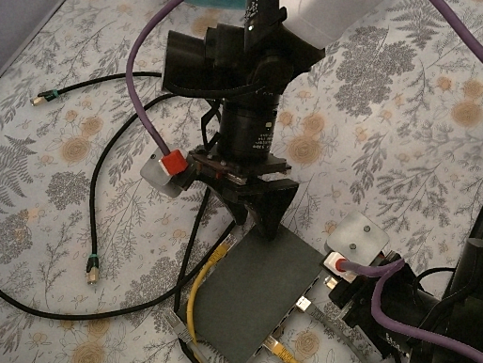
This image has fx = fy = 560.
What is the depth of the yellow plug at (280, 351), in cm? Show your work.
Actual size ≈ 3.4 cm
Edges: (266, 339), (290, 360)
Size in pixels = √((290 - 266)² + (360 - 339)²) = 32 px
Distance = focal length · actual size / size in pixels = 560 · 3.4 / 32 = 59.5 cm
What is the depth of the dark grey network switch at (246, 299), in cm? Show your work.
Actual size ≈ 15.8 cm
Edges: (209, 344), (298, 236)
Size in pixels = √((298 - 209)² + (344 - 236)²) = 140 px
Distance = focal length · actual size / size in pixels = 560 · 15.8 / 140 = 63.2 cm
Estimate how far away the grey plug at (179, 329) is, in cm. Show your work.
Actual size ≈ 4.4 cm
Edges: (165, 310), (189, 342)
Size in pixels = √((189 - 165)² + (342 - 310)²) = 40 px
Distance = focal length · actual size / size in pixels = 560 · 4.4 / 40 = 61.6 cm
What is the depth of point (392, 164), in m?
0.724
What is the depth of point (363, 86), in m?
0.776
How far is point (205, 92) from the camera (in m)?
0.523
